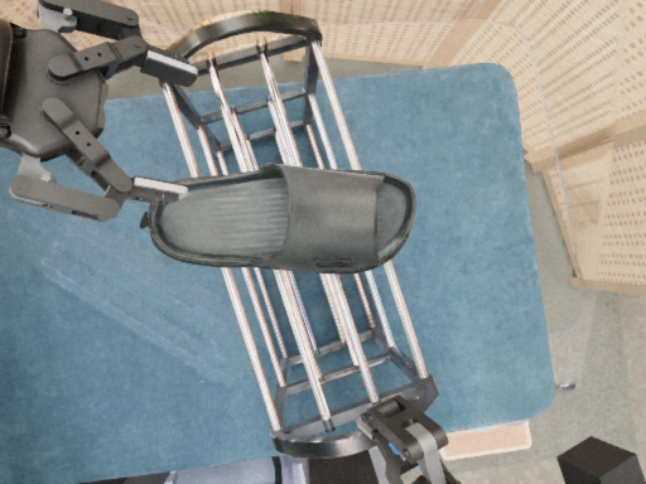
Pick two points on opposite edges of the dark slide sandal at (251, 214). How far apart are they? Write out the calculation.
Physical span ~ 27.2 cm
Opposite edges: (147, 209), (412, 224)
Span in the image = sqrt((412 - 147)**2 + (224 - 209)**2) = 265 px
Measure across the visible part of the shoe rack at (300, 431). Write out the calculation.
Physical span ~ 18.3 cm
Opposite edges: (253, 370), (412, 324)
Span in the image = sqrt((412 - 253)**2 + (370 - 324)**2) = 166 px
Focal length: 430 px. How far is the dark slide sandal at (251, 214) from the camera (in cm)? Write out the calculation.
Distance from the camera = focal length * physical span / span in the image = 430 * 27.2 / 265 = 44.1 cm
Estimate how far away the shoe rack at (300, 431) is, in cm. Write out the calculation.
Distance from the camera = focal length * physical span / span in the image = 430 * 18.3 / 166 = 47.4 cm
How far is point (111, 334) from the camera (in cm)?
80.1
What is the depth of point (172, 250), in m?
0.431
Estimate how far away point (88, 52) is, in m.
0.274
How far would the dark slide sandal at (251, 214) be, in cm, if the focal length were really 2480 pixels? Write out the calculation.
Distance from the camera = focal length * physical span / span in the image = 2480 * 27.2 / 265 = 254.6 cm
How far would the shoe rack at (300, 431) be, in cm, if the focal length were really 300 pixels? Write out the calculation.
Distance from the camera = focal length * physical span / span in the image = 300 * 18.3 / 166 = 33.1 cm
